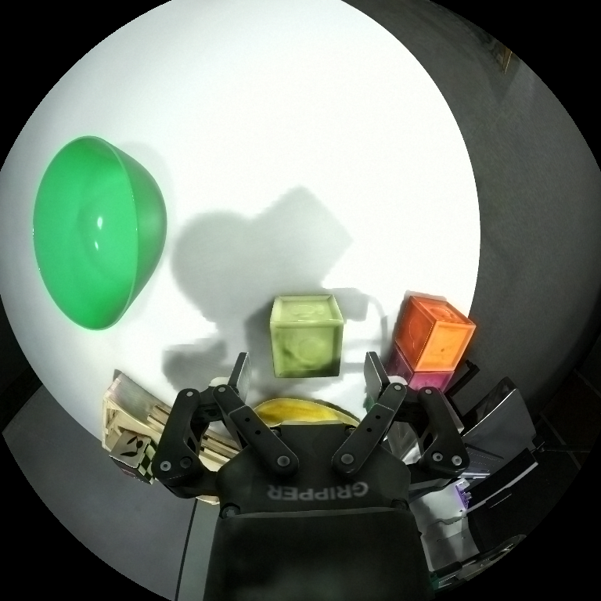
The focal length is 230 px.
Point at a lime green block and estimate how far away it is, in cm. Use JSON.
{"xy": [308, 332], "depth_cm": 16.6}
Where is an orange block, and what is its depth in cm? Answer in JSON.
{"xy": [428, 328], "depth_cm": 17.5}
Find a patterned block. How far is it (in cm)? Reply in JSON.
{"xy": [131, 447], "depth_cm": 27.5}
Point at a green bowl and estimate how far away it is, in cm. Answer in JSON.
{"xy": [81, 210], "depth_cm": 13.9}
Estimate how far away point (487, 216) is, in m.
0.85
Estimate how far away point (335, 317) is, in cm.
16.8
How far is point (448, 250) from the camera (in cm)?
19.2
